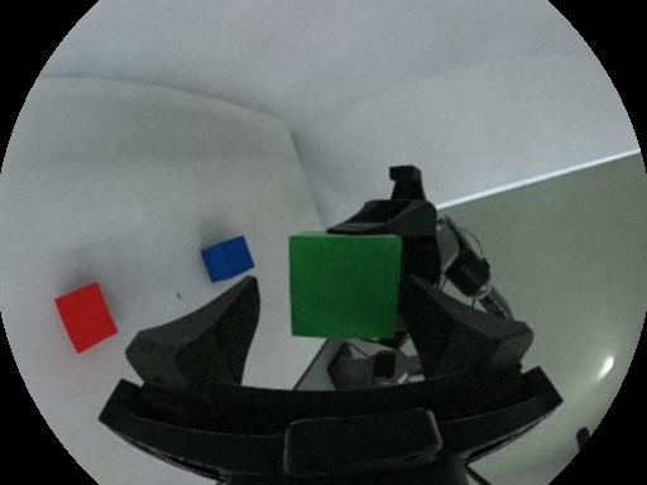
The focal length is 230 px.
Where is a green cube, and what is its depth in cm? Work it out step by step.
Location: (339, 307)
Opposite edges: (289, 284), (399, 284)
Size in the image = 399 - 289 = 110 px
Real size: about 4.9 cm
Distance from the camera = focal length * real size / size in the image = 230 * 4.9 / 110 = 10.2 cm
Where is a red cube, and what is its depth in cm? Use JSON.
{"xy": [97, 322], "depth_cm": 11.8}
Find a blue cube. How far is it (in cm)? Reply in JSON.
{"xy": [233, 258], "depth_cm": 28.5}
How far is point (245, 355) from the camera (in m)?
0.091
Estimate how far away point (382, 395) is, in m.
0.042
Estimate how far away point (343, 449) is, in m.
0.018
